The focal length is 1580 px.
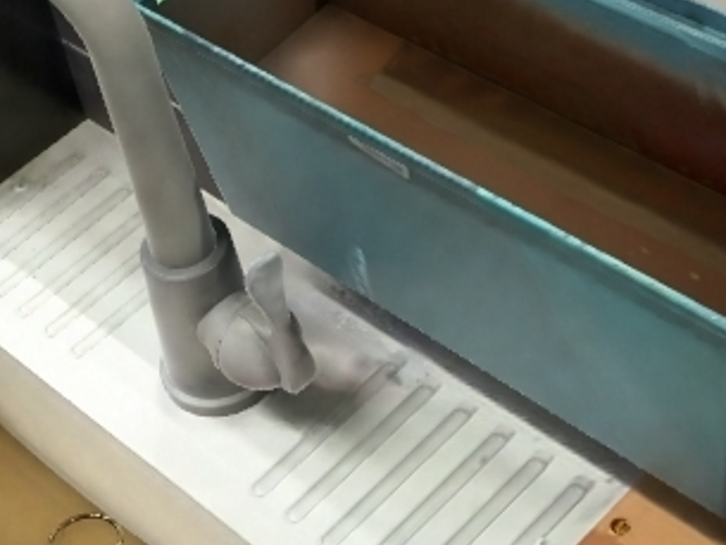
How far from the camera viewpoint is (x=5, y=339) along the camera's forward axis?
0.662 m

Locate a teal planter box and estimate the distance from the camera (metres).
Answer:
[491, 182], 0.547 metres

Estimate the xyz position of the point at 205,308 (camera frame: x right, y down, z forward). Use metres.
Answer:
(-0.058, 0.013, 0.582)

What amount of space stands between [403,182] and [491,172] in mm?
65

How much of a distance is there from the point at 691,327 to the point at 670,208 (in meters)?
0.101

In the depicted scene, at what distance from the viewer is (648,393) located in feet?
1.583

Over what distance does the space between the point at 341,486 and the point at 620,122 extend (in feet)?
0.555

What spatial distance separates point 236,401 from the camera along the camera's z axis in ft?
2.025

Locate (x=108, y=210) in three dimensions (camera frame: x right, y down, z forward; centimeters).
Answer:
(-11.6, -2.8, 71.0)

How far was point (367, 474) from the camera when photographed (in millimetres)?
596

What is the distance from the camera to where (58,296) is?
26.59 inches

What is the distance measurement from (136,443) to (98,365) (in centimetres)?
4.6

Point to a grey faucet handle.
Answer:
(251, 346)

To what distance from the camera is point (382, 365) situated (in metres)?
0.630

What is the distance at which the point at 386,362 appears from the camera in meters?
0.631

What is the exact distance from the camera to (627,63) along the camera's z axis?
52.3 cm
